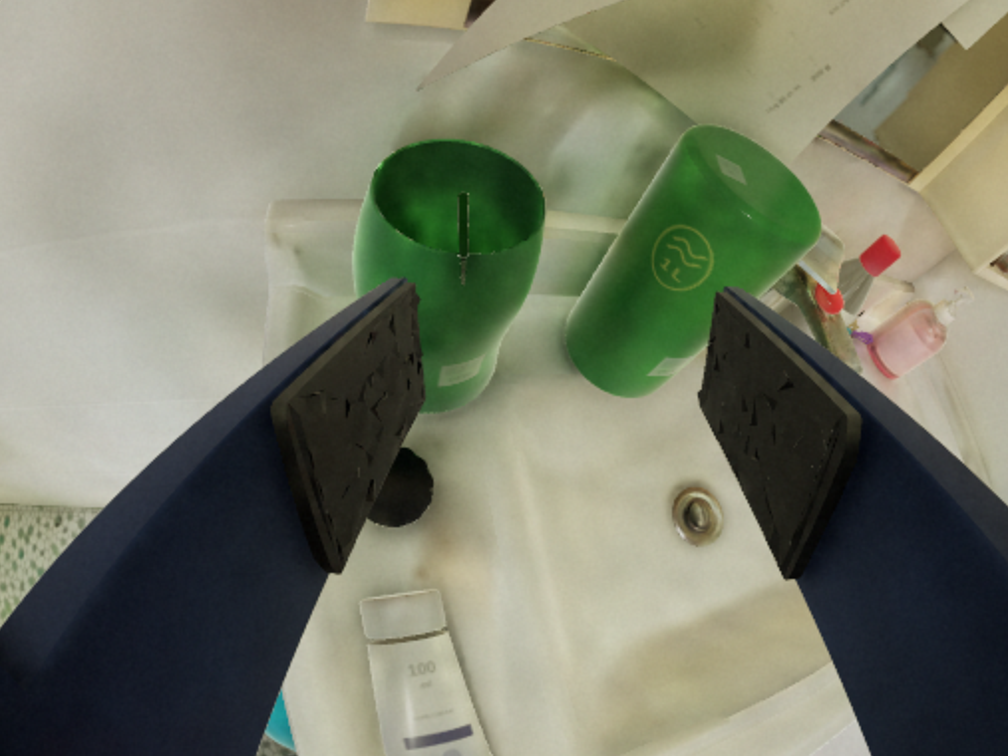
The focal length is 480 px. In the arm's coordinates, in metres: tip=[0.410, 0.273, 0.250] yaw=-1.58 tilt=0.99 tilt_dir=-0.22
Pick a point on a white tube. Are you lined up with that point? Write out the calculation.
White tube: at (432, 755)
Where the gripper would land if it went straight down: (439, 542)
Error right in the image ≈ -0.002 m
Error up in the image ≈ -0.138 m
Image right, in the arm's axes = (cos(yaw), sin(yaw)) = (cos(-1.58), sin(-1.58)) = (-0.009, -1.000)
Image up, in the arm's axes = (-sin(yaw), cos(yaw)) = (1.000, -0.009)
Move = error right * image right + error up * image up = -0.002 * (-0.009, -1.000) + (-0.138) * (1.000, -0.009) = (-0.138, 0.003) m
Target = tip + move = (0.410, 0.273) + (-0.138, 0.003) = (0.272, 0.276) m
Distance to move = sqrt((-0.138)^2 + 0.003^2) = 0.138 m
Lined up (within 0.02 m)? 0.138 >= 0.02, so no
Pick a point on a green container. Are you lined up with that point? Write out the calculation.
Green container: at (754, 197)
Where the gripper would land if it went straight down: (439, 542)
Error right in the image ≈ 0.116 m
Error up in the image ≈ 0.145 m
Image right, in the arm's axes = (cos(yaw), sin(yaw)) = (cos(-1.58), sin(-1.58)) = (-0.009, -1.000)
Image up, in the arm's axes = (-sin(yaw), cos(yaw)) = (1.000, -0.009)
Move = error right * image right + error up * image up = 0.116 * (-0.009, -1.000) + 0.145 * (1.000, -0.009) = (0.144, -0.117) m
Target = tip + move = (0.410, 0.273) + (0.144, -0.117) = (0.554, 0.156) m
Distance to move = sqrt(0.144^2 + (-0.117)^2) = 0.186 m
Lined up (within 0.02 m)? 0.186 >= 0.02, so no
